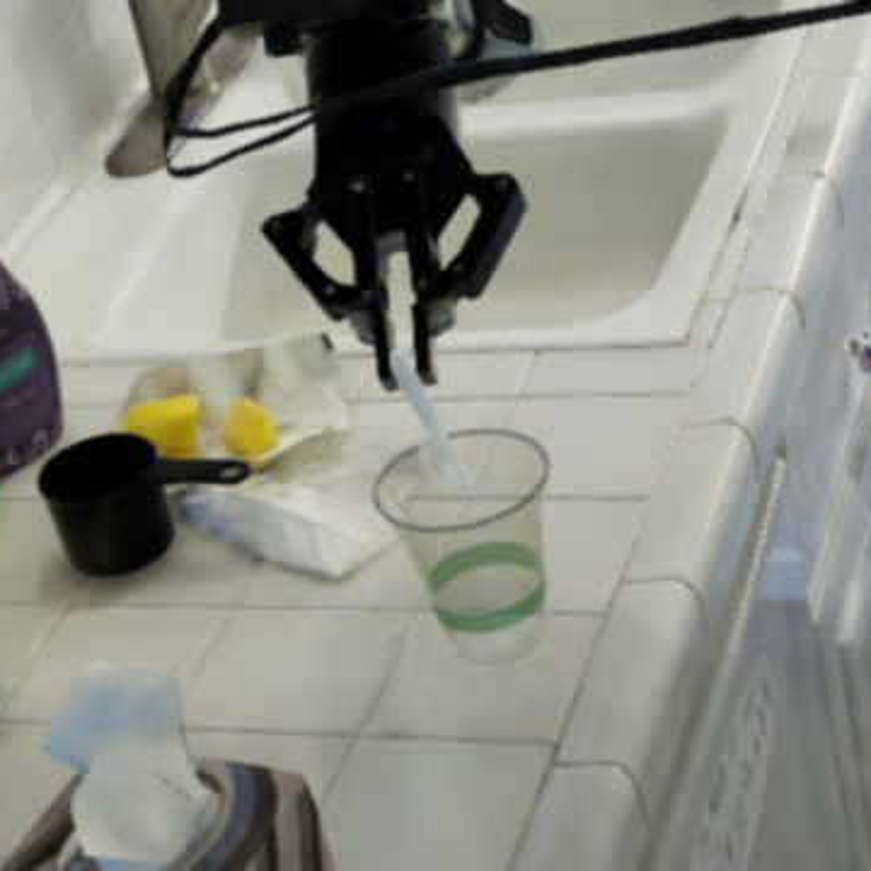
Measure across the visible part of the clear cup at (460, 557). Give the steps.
Physical size ≈ 12.6 cm
Endpoints: (460, 430), (460, 662)
Size in pixels = 662 - 430 = 232 px
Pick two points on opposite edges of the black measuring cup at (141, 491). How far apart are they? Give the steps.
Physical size ≈ 11.1 cm
Endpoints: (55, 527), (222, 459)
Size in pixels = √((222 - 55)² + (527 - 459)²) = 180 px
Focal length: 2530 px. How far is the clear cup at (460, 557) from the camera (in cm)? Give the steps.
Distance = focal length · physical size / size in pixels = 2530 · 12.6 / 232 = 137.4 cm
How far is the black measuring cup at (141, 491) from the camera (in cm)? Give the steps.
Distance = focal length · physical size / size in pixels = 2530 · 11.1 / 180 = 156.0 cm
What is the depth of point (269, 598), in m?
1.490
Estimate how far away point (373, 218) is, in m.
1.255
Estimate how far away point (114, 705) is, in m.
1.127
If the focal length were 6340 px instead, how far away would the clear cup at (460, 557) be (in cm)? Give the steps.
Distance = focal length · physical size / size in pixels = 6340 · 12.6 / 232 = 344.3 cm
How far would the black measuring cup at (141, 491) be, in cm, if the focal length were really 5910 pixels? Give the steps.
Distance = focal length · physical size / size in pixels = 5910 · 11.1 / 180 = 364.4 cm
